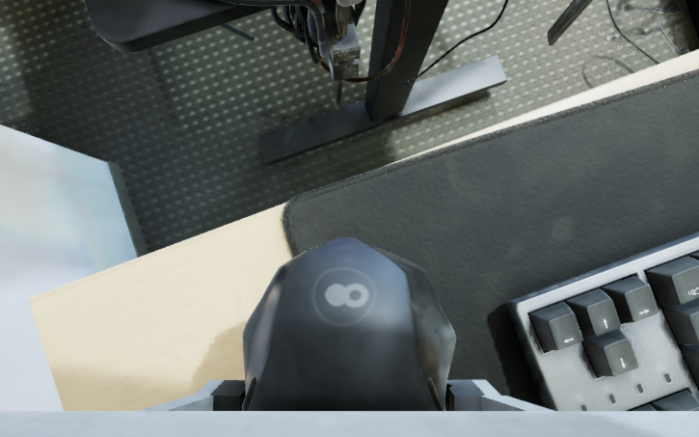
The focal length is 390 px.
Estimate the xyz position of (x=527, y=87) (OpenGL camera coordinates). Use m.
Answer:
(0.462, 0.339, -1.008)

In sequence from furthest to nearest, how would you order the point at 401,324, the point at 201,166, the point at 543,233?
the point at 201,166 > the point at 543,233 > the point at 401,324

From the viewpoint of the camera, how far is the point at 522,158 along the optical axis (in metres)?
0.21

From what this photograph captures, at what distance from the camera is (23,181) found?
2.245 ft

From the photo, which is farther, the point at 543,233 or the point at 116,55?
the point at 116,55

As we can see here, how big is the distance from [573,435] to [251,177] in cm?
98.1

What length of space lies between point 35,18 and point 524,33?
4.156 feet

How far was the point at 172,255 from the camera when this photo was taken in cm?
21.6

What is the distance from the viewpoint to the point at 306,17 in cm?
43.1

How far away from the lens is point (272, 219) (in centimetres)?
21.6

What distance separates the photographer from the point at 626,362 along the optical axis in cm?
17.8

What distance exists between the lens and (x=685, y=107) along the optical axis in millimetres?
215

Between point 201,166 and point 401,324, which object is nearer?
point 401,324

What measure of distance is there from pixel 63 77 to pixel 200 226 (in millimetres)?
522

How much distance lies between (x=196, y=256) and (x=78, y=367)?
8.5 cm

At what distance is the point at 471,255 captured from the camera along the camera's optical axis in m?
0.21

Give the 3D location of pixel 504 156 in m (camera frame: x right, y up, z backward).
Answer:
(0.085, 0.034, -0.215)

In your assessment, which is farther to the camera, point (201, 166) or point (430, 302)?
point (201, 166)

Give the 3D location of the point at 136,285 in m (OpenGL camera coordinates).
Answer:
(-0.116, -0.036, -0.215)

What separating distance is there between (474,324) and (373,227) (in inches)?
2.95

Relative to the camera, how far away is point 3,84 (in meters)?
1.01

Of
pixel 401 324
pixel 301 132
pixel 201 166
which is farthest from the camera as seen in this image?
pixel 201 166

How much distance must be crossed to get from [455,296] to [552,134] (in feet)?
0.34
